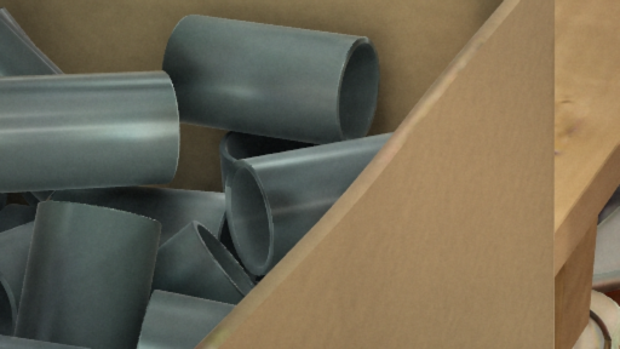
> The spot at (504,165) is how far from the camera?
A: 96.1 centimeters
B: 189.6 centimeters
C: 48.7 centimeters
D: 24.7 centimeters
C
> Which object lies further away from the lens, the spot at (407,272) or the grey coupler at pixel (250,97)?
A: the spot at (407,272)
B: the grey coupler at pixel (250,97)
B
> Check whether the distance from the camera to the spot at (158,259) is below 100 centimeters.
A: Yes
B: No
A
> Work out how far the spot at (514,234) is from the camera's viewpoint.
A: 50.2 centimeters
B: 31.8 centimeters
A
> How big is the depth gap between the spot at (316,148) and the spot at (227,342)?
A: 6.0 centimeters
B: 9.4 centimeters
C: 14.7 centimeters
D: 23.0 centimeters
C
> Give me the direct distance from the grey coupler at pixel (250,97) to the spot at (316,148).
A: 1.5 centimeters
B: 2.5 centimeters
B
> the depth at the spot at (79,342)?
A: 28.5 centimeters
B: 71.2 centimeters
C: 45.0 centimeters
C
